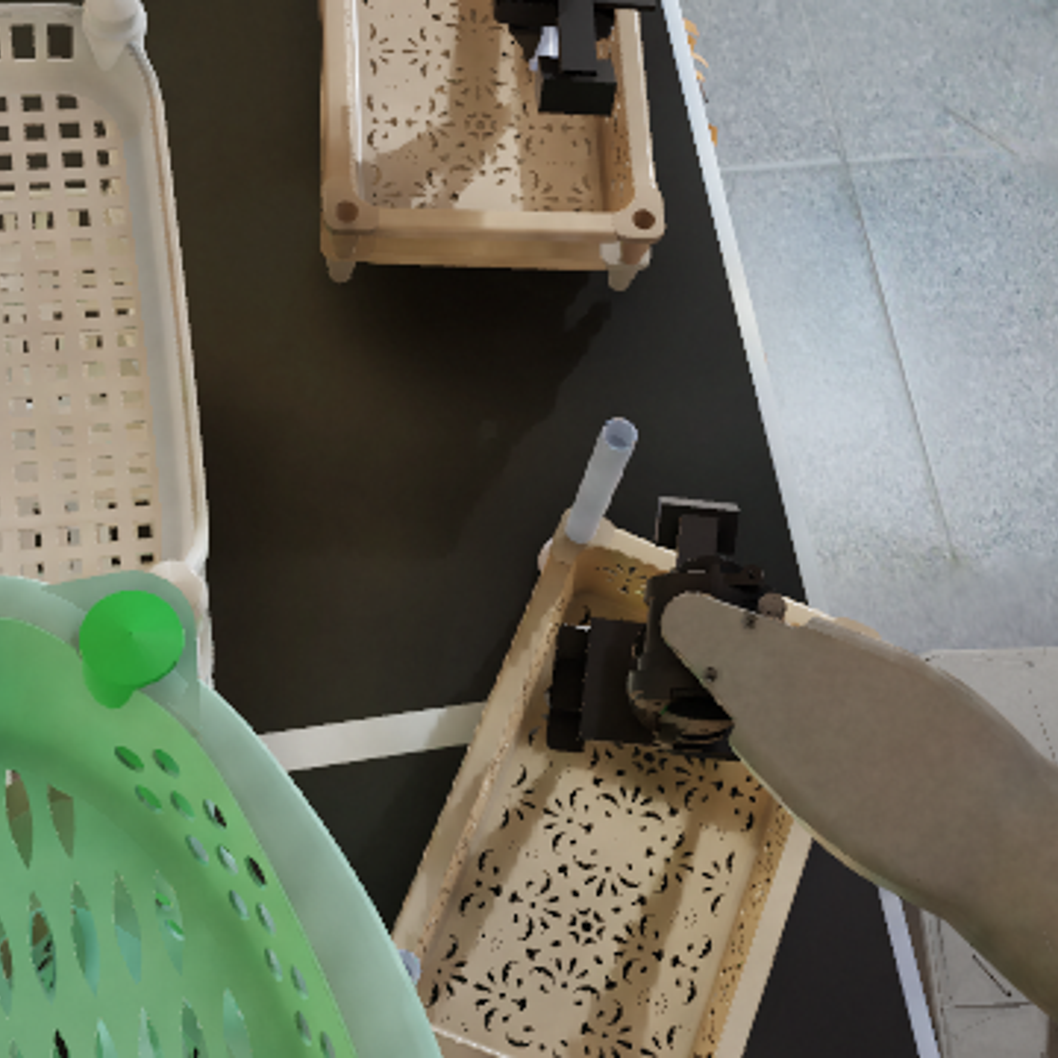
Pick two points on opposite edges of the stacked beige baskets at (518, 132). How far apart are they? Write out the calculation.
True size: about 19.4 cm
Opposite edges: (324, 132), (648, 132)
Size in pixels = 648 - 324 = 324 px
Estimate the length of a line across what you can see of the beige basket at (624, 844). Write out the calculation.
True size: about 19.6 cm
Opposite edges: (461, 762), (793, 898)
Size in pixels = sqrt((793 - 461)^2 + (898 - 762)^2) = 359 px
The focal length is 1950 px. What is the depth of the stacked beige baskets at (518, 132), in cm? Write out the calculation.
Depth = focal length * true size / size in pixels = 1950 * 19.4 / 324 = 116.8 cm
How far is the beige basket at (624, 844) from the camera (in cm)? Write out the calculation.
Depth = focal length * true size / size in pixels = 1950 * 19.6 / 359 = 106.5 cm
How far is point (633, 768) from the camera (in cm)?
112.6
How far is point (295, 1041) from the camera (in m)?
0.591
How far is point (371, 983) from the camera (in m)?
0.559
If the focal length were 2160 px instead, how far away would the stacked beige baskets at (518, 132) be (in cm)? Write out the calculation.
Depth = focal length * true size / size in pixels = 2160 * 19.4 / 324 = 129.3 cm
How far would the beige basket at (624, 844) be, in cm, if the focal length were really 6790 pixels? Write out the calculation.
Depth = focal length * true size / size in pixels = 6790 * 19.6 / 359 = 370.7 cm
